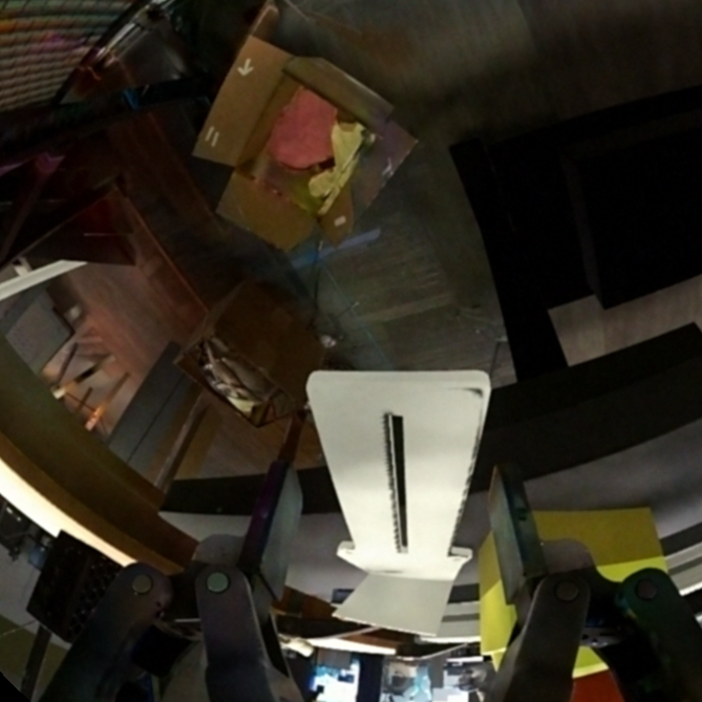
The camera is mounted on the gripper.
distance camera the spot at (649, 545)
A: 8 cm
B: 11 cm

B

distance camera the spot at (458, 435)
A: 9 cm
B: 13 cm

A

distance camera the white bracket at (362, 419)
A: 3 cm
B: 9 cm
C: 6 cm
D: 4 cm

B

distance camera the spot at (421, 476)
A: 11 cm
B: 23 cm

A

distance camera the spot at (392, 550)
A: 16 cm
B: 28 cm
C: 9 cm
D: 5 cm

A

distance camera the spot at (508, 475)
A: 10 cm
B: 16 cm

A

